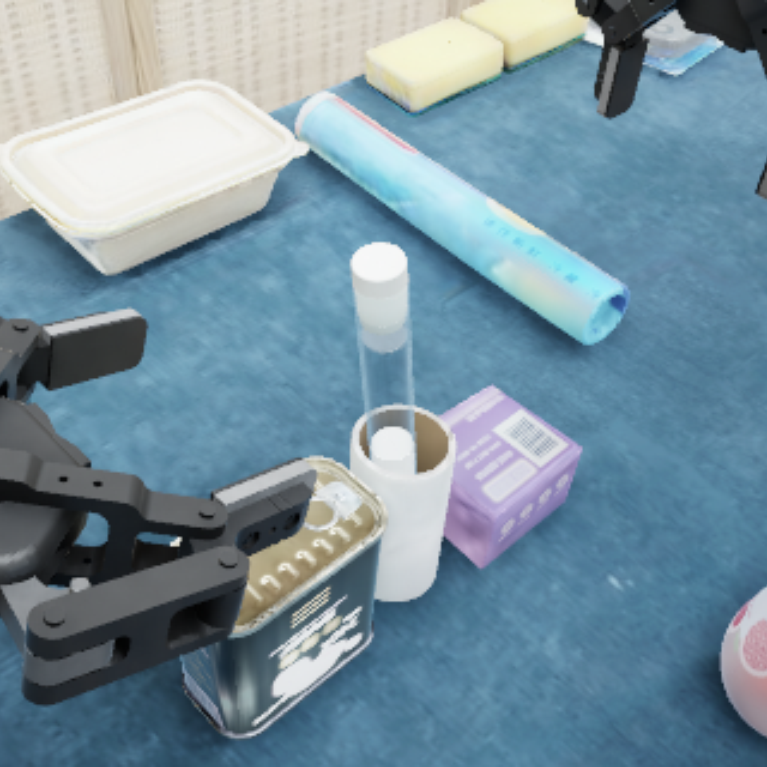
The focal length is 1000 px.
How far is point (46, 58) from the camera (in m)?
1.087
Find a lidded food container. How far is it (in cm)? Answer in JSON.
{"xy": [121, 260], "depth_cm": 65.9}
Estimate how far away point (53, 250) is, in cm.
68.7
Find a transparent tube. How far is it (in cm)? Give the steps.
Location: (382, 331)
Edge pixels: (361, 380), (412, 378)
Size in the image = √((412 − 361)² + (380 − 378)²) = 51 px
Real size ≈ 2.0 cm
Distance from the camera = focal length × real size ÷ size in the image = 1000 × 2.0 ÷ 51 = 39.2 cm
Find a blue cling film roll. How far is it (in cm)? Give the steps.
Location: (382, 176)
Edge pixels: (440, 244), (477, 189)
Size in the image = √((477 − 440)² + (244 − 189)²) = 66 px
Real size ≈ 4.5 cm
Distance from the camera = focal length × real size ÷ size in the image = 1000 × 4.5 ÷ 66 = 68.2 cm
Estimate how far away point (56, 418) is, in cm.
57.8
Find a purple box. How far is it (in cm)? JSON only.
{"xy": [487, 492], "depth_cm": 49.5}
